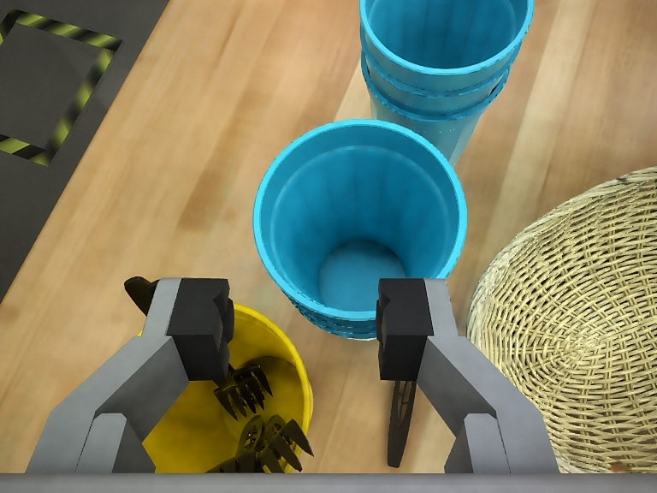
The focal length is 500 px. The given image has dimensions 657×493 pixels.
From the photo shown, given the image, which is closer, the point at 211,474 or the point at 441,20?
the point at 211,474

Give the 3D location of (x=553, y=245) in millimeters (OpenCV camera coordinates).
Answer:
(137, -1, 307)

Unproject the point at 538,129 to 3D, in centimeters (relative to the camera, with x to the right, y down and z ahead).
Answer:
(15.3, -8.5, 36.6)

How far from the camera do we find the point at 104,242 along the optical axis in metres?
0.369

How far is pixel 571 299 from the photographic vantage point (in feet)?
1.067

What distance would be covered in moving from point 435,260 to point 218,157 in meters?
0.230

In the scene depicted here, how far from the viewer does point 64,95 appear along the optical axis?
160.1cm

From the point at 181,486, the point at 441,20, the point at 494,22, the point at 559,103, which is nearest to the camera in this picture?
the point at 181,486

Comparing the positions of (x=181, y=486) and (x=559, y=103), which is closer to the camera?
(x=181, y=486)

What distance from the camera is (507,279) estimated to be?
307 millimetres

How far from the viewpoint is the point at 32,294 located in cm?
36.2

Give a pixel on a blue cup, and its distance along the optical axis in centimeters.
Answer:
[406, 209], 23.4 centimeters

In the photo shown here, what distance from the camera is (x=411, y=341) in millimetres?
102

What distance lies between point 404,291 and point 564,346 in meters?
0.250

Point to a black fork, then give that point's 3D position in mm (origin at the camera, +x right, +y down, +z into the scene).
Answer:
[276, 447], at (-19, 74, 184)

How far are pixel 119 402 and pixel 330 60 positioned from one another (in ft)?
1.165

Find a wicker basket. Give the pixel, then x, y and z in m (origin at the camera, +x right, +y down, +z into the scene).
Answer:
[496,352], at (0.101, 0.063, 0.301)

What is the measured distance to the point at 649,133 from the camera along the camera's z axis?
0.358 meters

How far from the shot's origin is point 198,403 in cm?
29.0

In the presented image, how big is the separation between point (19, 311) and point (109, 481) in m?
0.344
